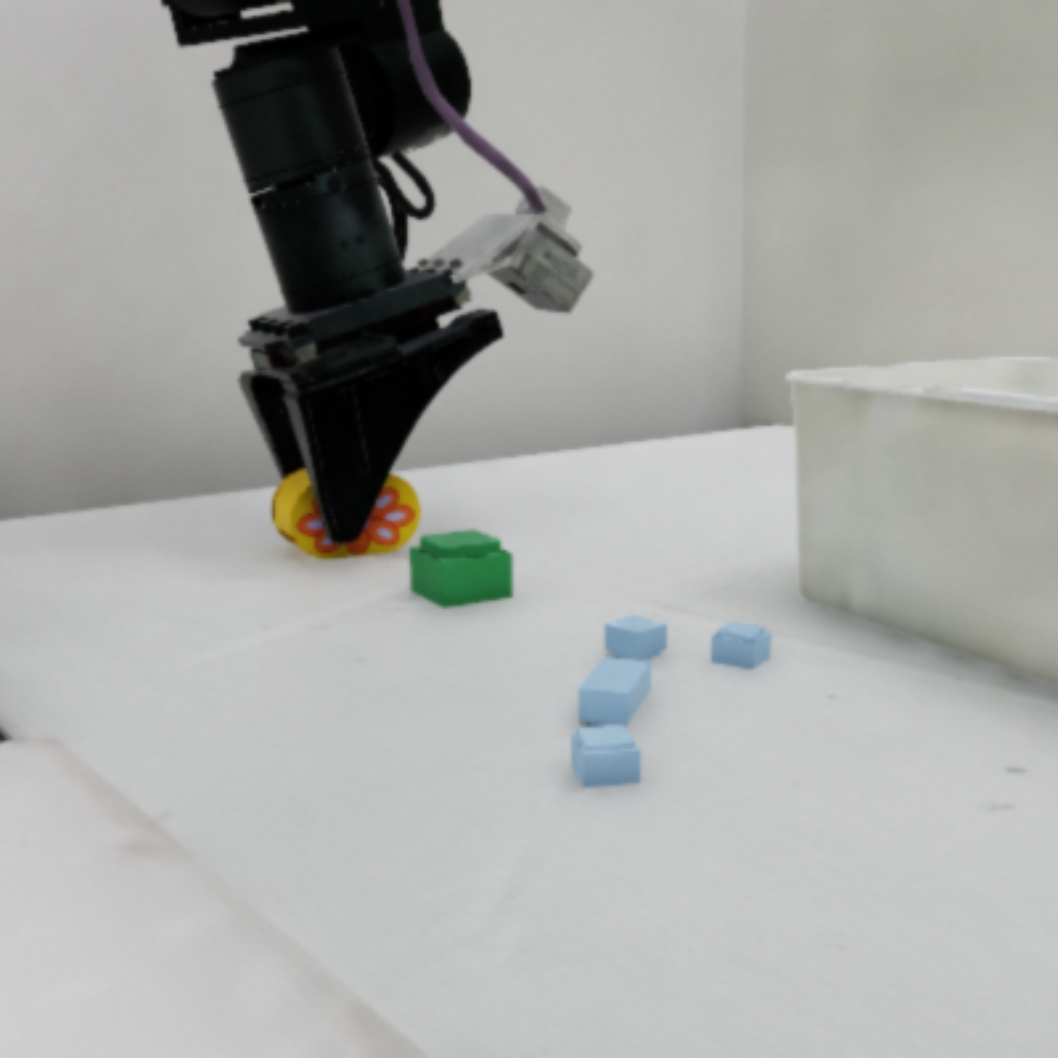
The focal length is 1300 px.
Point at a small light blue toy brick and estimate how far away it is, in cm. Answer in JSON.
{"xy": [604, 765], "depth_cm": 34.8}
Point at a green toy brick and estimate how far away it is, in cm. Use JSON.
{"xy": [490, 575], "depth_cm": 53.0}
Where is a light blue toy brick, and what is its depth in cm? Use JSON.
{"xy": [607, 704], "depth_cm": 39.1}
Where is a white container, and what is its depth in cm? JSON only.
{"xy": [956, 525], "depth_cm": 45.1}
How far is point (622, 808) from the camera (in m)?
0.336
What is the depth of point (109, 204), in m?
0.772
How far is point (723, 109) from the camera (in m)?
1.102
